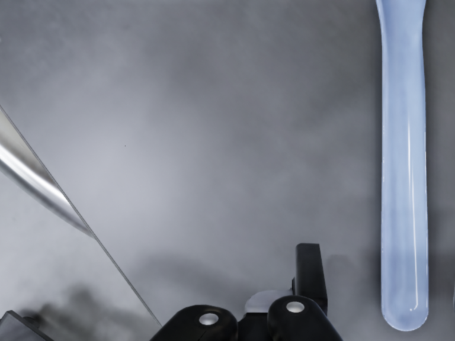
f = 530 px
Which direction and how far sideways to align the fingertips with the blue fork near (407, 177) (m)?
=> Probably 0.013 metres to the right.
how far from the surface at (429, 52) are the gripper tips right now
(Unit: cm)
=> Roughly 8.9 centimetres.
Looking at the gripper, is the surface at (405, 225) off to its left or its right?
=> Should be right.
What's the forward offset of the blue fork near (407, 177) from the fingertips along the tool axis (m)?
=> It's 0.036 metres.
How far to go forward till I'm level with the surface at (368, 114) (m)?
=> Around 0.049 metres forward.
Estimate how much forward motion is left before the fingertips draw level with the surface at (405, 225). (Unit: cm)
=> Roughly 3.0 centimetres ahead of the tips.
